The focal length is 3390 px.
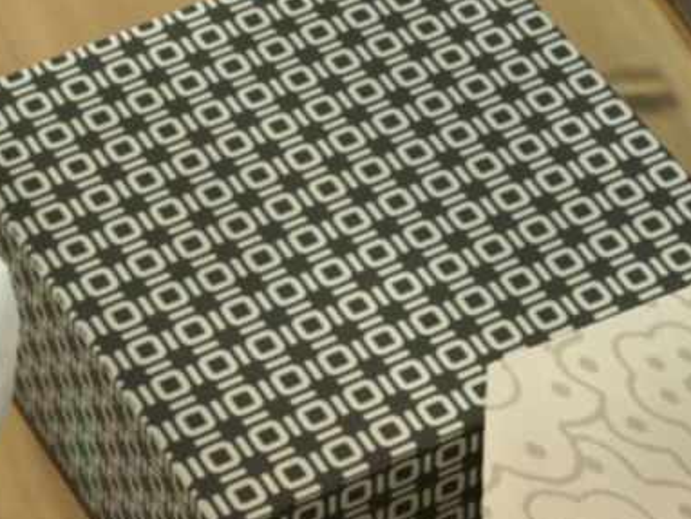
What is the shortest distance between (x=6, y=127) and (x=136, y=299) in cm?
4.7

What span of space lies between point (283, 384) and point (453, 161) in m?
0.058

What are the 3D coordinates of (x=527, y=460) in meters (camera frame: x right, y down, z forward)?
(0.026, 0.029, 0.484)

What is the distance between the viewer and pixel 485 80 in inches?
23.28

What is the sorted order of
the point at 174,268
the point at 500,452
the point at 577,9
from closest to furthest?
1. the point at 500,452
2. the point at 174,268
3. the point at 577,9

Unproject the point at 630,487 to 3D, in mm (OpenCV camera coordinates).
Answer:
(41, 33, 490)

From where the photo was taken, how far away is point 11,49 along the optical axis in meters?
0.683

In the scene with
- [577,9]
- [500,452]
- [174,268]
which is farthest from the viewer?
[577,9]

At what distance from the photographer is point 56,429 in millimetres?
588

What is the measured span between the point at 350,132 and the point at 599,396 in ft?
0.360

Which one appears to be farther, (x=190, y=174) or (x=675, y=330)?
(x=190, y=174)

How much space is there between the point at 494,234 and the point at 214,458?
6.7 cm

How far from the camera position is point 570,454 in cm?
48.6

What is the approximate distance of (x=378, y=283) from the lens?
1.832ft

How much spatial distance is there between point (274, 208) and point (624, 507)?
0.106m

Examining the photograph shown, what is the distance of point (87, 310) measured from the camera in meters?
0.554

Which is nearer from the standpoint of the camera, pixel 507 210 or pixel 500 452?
pixel 500 452

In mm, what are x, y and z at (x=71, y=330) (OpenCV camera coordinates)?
(-45, 12, 555)

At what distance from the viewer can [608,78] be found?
67.7 centimetres

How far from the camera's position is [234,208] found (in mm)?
570

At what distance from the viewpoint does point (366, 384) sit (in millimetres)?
543

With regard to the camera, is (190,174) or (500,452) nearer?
(500,452)
